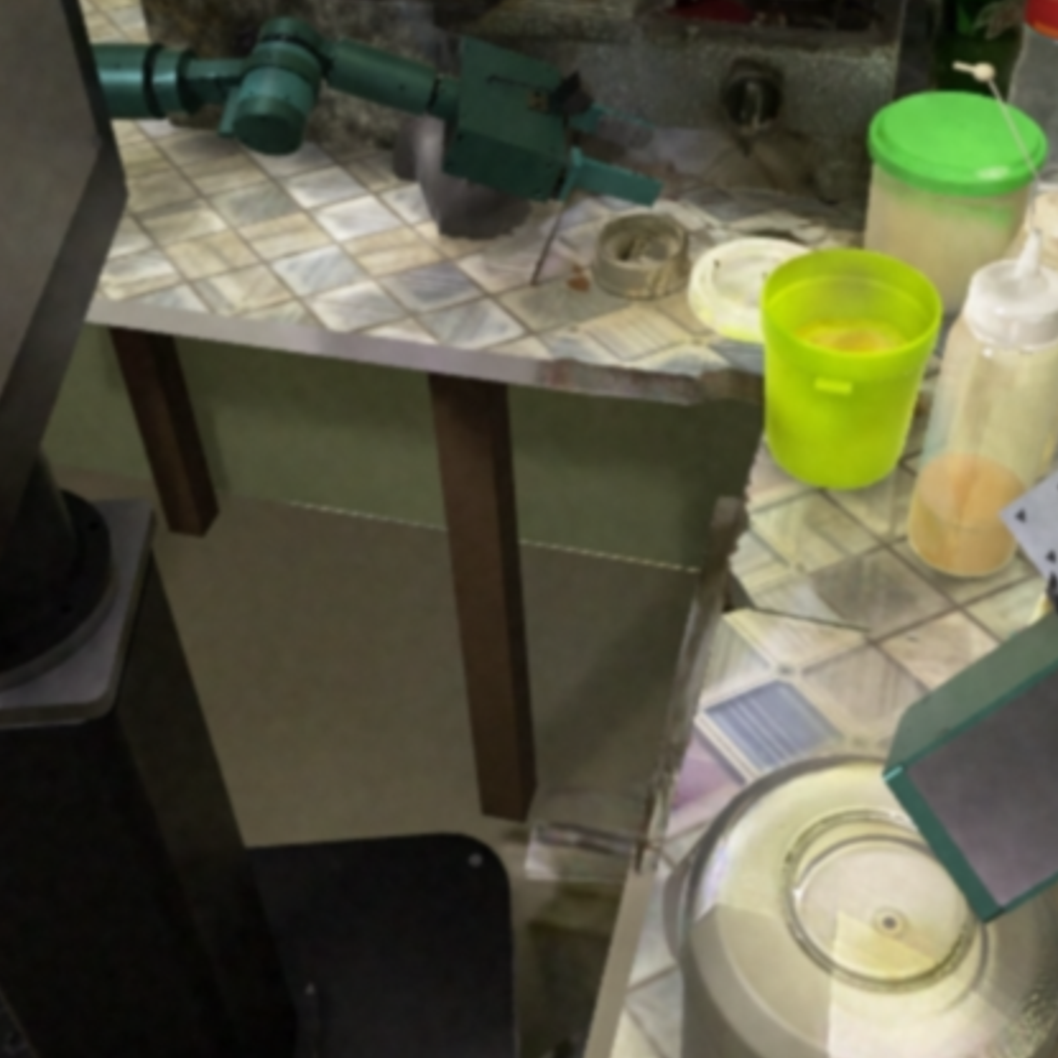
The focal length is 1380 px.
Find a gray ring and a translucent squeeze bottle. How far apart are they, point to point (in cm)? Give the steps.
Gray ring: at (676, 266), depth ~ 116.9 cm
Translucent squeeze bottle: at (1015, 404), depth ~ 82.5 cm
Gap in the image plane ~ 21.1 cm
Depth gap = 116.9 - 82.5 = 34.4 cm
Total distance = sqrt(gap in the image plane**2 + depth gap**2) = sqrt(21.1**2 + 34.4**2) = 40.4 cm
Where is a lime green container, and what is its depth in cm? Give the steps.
Location: (822, 365)
Opposite edges: (851, 249), (851, 488)
Span in pixels = 488 - 249 = 239 px
Physical span ~ 17.1 cm
Distance from the camera = focal length * physical span / span in pixels = 1380 * 17.1 / 239 = 98.7 cm
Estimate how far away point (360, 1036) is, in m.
1.194
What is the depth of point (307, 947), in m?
1.257
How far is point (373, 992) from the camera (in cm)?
122.4
